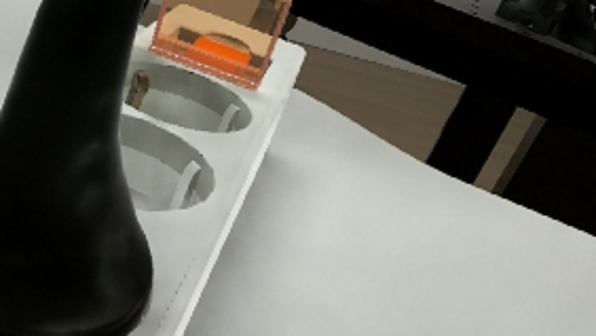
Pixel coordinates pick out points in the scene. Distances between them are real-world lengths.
pixel (7, 106) to pixel (94, 144) straight line	0.01 m
pixel (394, 210) distance from lens	0.26 m
distance pixel (394, 210) to pixel (30, 288)	0.19 m
pixel (7, 106) camera distance	0.08 m
pixel (30, 288) z distance from camera	0.09 m
pixel (427, 161) depth beyond pixel (168, 193)	1.17 m
pixel (94, 144) z-depth	0.09 m
distance from pixel (427, 161) to pixel (168, 193)	1.20 m
